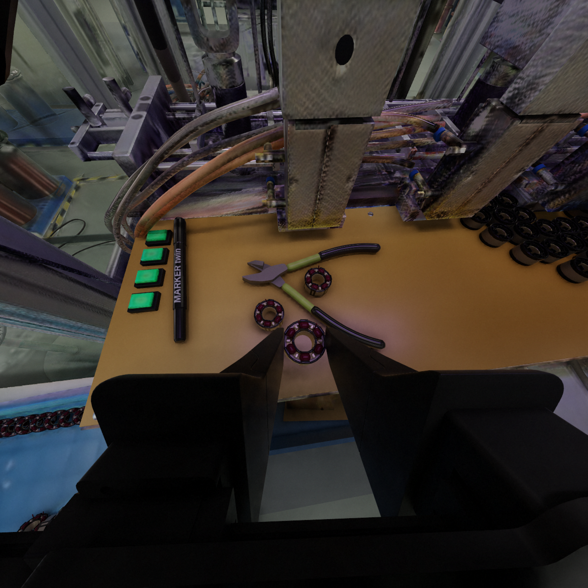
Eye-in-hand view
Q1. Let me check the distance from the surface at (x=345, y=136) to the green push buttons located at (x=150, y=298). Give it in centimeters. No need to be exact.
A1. 20 cm

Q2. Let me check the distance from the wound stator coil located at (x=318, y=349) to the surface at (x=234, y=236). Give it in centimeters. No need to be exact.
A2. 17 cm

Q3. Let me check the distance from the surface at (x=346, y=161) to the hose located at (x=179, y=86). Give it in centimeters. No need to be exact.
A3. 42 cm

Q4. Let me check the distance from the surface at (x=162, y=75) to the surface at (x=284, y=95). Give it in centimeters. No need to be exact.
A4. 83 cm

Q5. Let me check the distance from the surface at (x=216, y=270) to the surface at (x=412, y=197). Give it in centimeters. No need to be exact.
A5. 25 cm

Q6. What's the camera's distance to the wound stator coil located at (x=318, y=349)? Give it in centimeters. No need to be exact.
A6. 11 cm

